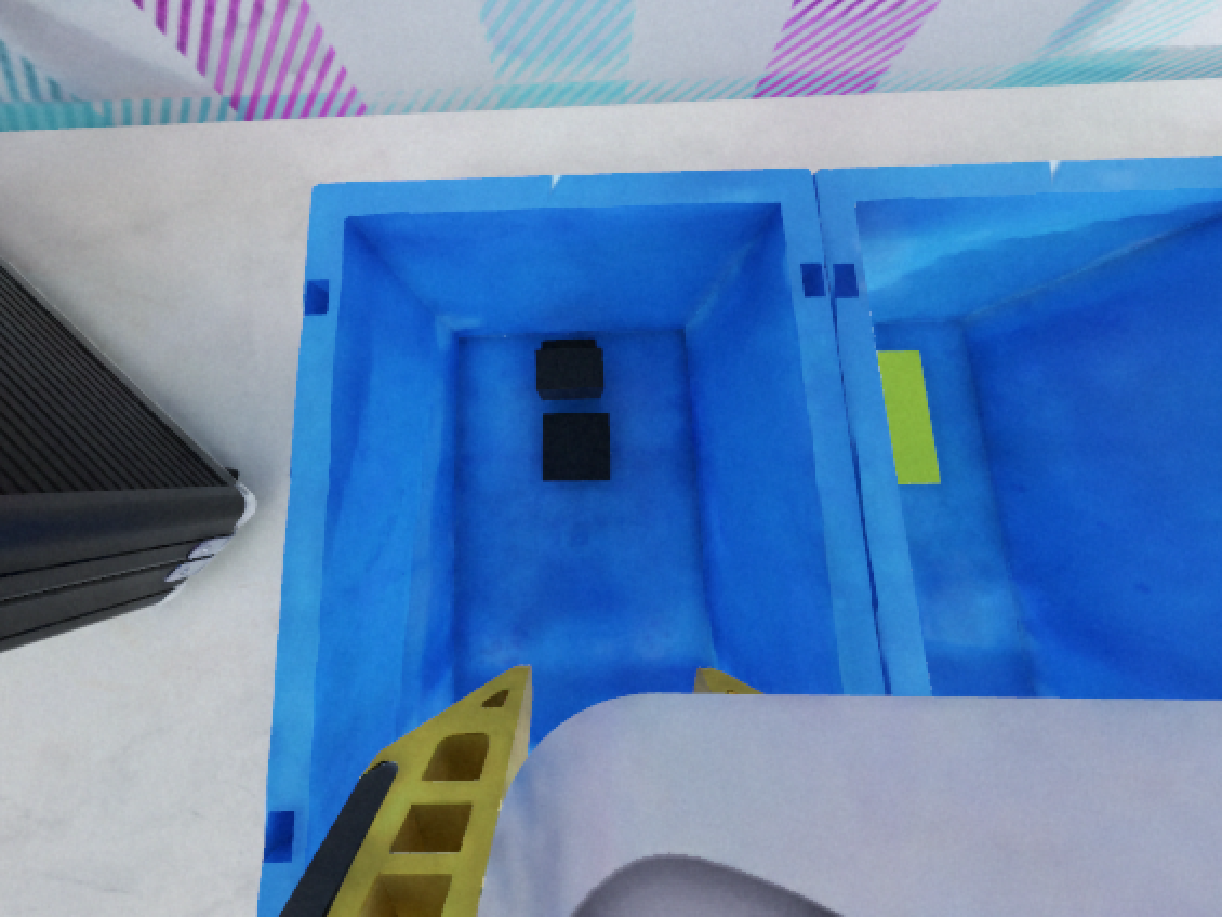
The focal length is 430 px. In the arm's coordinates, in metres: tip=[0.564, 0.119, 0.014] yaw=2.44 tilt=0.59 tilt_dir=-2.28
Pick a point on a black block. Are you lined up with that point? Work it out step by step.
Black block: pixel (585, 457)
Spot straight below the gripper: (596, 575)
Offset right in the picture ≈ -0.007 m
Offset up in the picture ≈ 0.057 m
Picture right, in the arm's axes = (cos(yaw), sin(yaw)) = (cos(2.44), sin(2.44)) = (-0.764, 0.645)
Picture up, in the arm's axes = (-sin(yaw), cos(yaw)) = (-0.645, -0.764)
Move = offset right × picture right + offset up × picture up = -0.007 × (-0.764, 0.645) + 0.057 × (-0.645, -0.764) = (-0.031, -0.048) m
Target = tip + move = (0.564, 0.119) + (-0.031, -0.048) = (0.533, 0.071) m
Length of the move = √((-0.031)² + (-0.048)²) = 0.057 m
Lined up (within 0.02 m)? 0.057 ≥ 0.02, so no
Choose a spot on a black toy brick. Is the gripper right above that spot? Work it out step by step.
Black toy brick: pixel (574, 373)
Spot straight below the gripper: (596, 575)
Offset right in the picture ≈ -0.010 m
Offset up in the picture ≈ 0.096 m
Picture right, in the arm's axes = (cos(yaw), sin(yaw)) = (cos(2.44), sin(2.44)) = (-0.764, 0.645)
Picture up, in the arm's axes = (-sin(yaw), cos(yaw)) = (-0.645, -0.764)
Move = offset right × picture right + offset up × picture up = -0.010 × (-0.764, 0.645) + 0.096 × (-0.645, -0.764) = (-0.054, -0.080) m
Target = tip + move = (0.564, 0.119) + (-0.054, -0.080) = (0.510, 0.039) m
Length of the move = √((-0.054)² + (-0.080)²) = 0.097 m
Lined up (within 0.02 m)? 0.097 ≥ 0.02, so no
